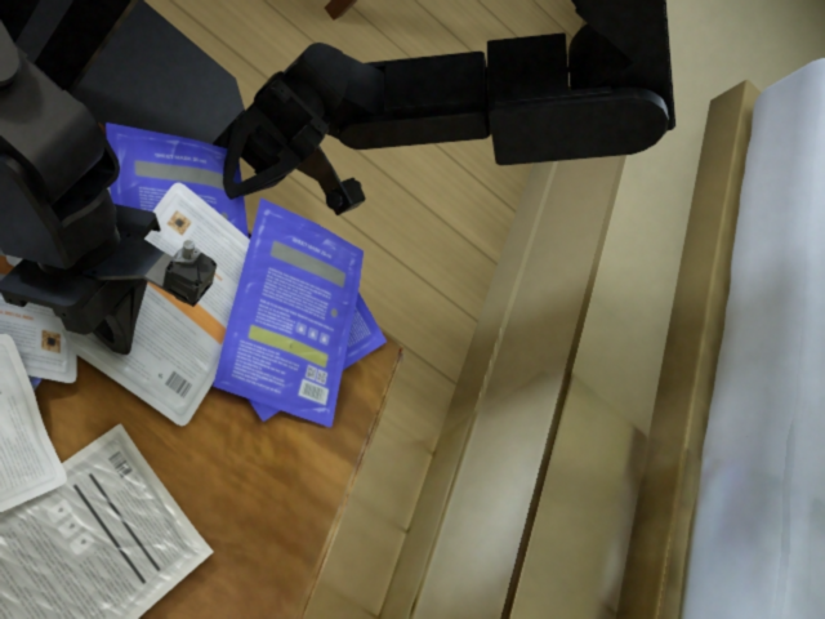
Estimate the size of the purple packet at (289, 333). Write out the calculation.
True size ~ 16.8 cm
Edge pixels: (271, 407), (317, 224)
Size in pixels = sqrt((317 - 271)**2 + (407 - 224)**2) = 189 px
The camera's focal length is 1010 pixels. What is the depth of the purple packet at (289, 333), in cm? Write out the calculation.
Distance from the camera = focal length * true size / size in pixels = 1010 * 16.8 / 189 = 89.8 cm
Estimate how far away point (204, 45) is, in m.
1.951
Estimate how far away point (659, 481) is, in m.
1.722
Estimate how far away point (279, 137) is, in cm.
91.1
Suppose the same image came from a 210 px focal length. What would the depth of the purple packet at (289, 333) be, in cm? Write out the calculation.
Distance from the camera = focal length * true size / size in pixels = 210 * 16.8 / 189 = 18.7 cm
